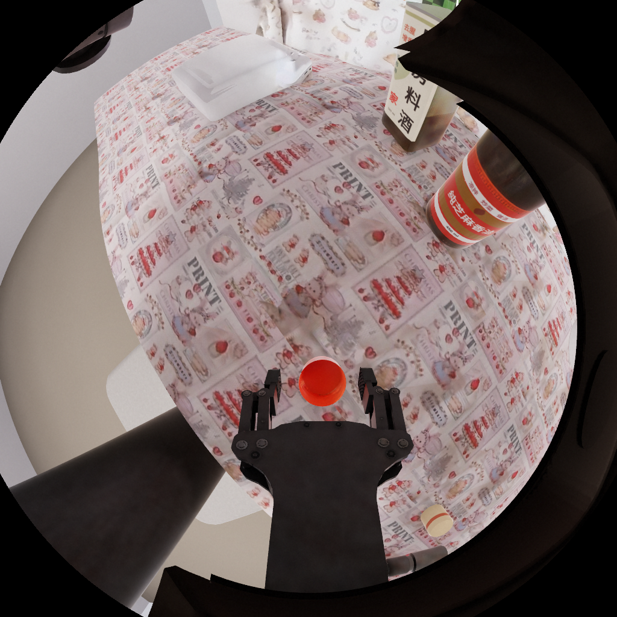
Q1. Need depth of the point at (99, 440) from the camera. In centimeters, please. Just the number.
A1. 66.6

Q2. How much distance separates the camera from the point at (178, 546)? In centimeters, please. Just the number.
A2. 61.0

Q3. closer to camera: the point at (288, 488) or the point at (327, 443)?
A3. point at (288, 488)

Q4. Given the point at (50, 277) and the point at (394, 461), return the one farther from the camera.
A4. point at (50, 277)

Q5. Quick one: depth of the point at (302, 494)? In centimeters, please. Just the number.
A5. 7.8

Q6. distance from the point at (327, 443) to the point at (288, 488)? In centimeters, please. Just the number.
A6. 3.1

